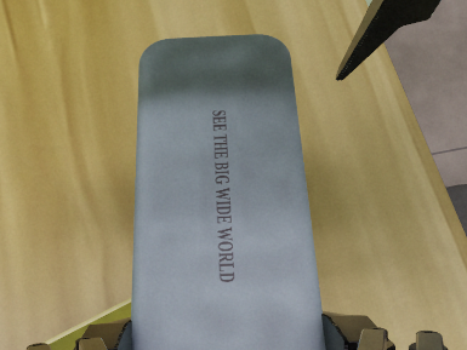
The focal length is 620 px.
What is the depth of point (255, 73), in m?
0.263
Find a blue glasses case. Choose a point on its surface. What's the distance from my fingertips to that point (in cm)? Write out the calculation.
Where the fingertips would meet: pixel (224, 319), depth ~ 24.1 cm
Blue glasses case: pixel (233, 133), depth ~ 24.9 cm
Forward = object depth - fingertip depth = 24.9 - 24.1 = 0.8 cm
Right of the fingertips ~ 0.4 cm
Down from the fingertips ~ -7.3 cm
Distance = sqrt(forward**2 + right**2 + down**2) = sqrt(0.8**2 + 0.4**2 + (-7.3)**2) = 7.4 cm
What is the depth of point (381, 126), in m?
0.424
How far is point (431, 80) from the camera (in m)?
1.365
